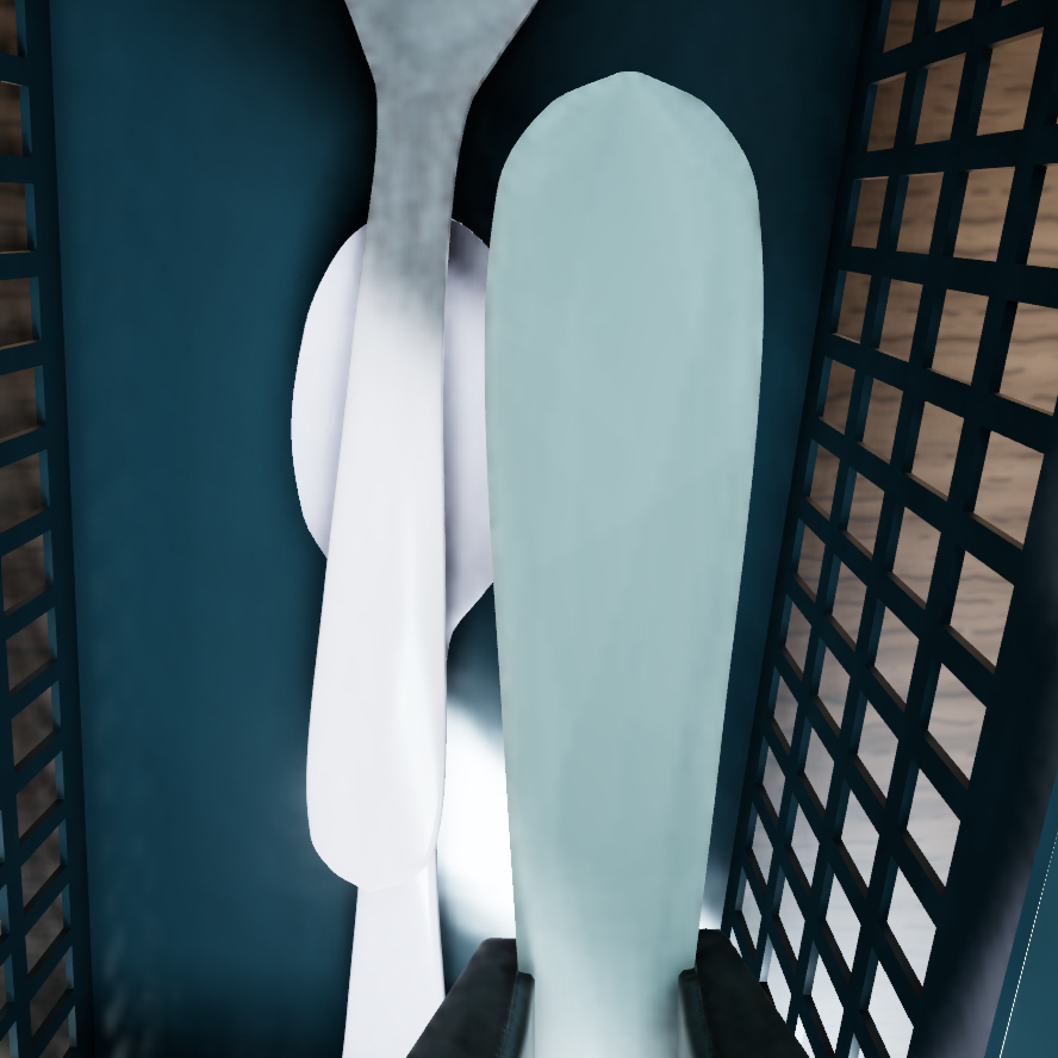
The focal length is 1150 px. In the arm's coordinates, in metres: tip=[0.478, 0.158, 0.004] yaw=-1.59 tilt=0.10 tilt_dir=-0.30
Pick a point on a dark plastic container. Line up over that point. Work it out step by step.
Dark plastic container: at (739, 39)
Going straight down, the gripper lands at: (586, 629)
Offset right in the image ≈ 0.018 m
Offset up in the image ≈ 0.079 m
Image right, in the arm's axes = (cos(yaw), sin(yaw)) = (cos(-1.59), sin(-1.59)) = (-0.019, -1.000)
Image up, in the arm's axes = (-sin(yaw), cos(yaw)) = (1.000, -0.019)
Move = offset right × image right + offset up × image up = 0.018 × (-0.019, -1.000) + 0.079 × (1.000, -0.019) = (0.079, -0.020) m
Goal = tip + move = (0.478, 0.158) + (0.079, -0.020) = (0.557, 0.138) m
Distance to move = √(0.079² + (-0.020)²) = 0.081 m
Lined up already (within 0.02 m)? 0.081 ≥ 0.02, so no
